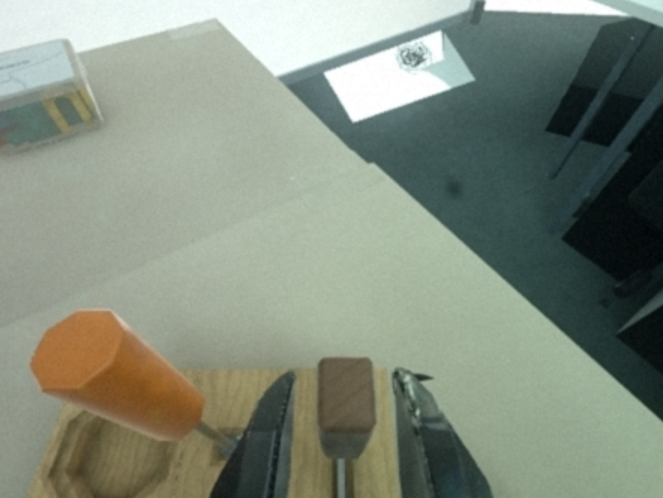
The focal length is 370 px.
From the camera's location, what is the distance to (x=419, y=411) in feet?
0.318

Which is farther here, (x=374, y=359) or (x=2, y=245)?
(x=2, y=245)

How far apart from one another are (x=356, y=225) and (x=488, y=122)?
1.609 m

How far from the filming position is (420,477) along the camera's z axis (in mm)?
86

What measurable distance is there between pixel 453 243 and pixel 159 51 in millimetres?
447

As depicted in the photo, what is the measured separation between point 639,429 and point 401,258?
17.3 centimetres

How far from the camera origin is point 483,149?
1.541 meters

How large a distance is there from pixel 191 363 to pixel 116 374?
0.182 m

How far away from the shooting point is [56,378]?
65mm

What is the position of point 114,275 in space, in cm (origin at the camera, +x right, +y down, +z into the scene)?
(-16.3, 2.0, 27.6)

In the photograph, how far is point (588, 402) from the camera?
0.221 m

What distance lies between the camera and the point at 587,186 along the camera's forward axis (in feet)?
3.560

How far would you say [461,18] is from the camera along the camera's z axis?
1082 mm

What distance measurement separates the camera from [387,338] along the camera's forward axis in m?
0.246

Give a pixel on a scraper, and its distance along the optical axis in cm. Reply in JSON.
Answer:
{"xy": [351, 390], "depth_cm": 9.1}

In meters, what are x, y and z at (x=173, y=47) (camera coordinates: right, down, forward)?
(-0.208, -0.266, 0.482)

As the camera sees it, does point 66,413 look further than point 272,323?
No

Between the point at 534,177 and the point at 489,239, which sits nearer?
the point at 489,239
